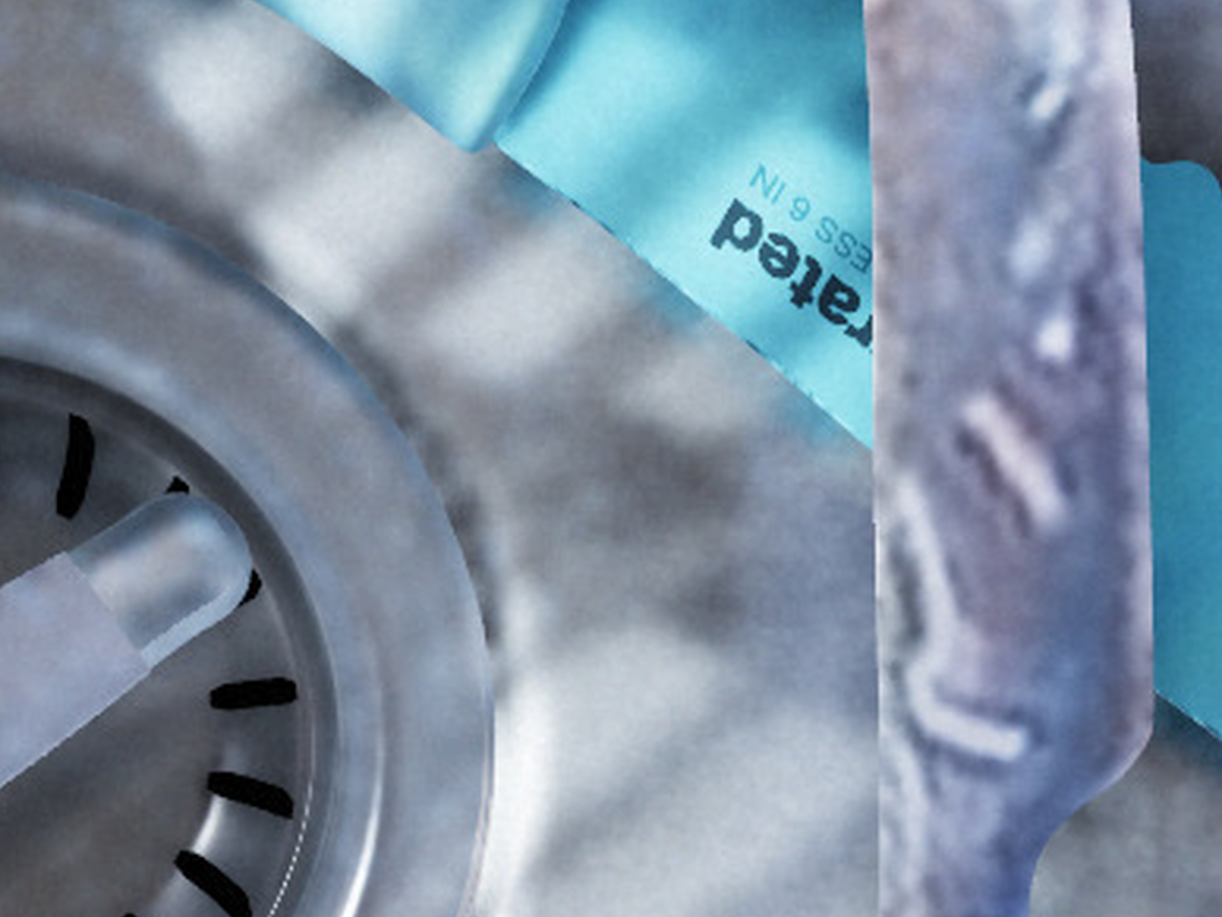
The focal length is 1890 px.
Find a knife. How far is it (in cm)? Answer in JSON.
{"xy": [1047, 549], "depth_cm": 14.4}
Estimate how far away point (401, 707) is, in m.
0.185
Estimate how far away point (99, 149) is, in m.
0.181
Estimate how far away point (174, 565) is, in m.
0.186
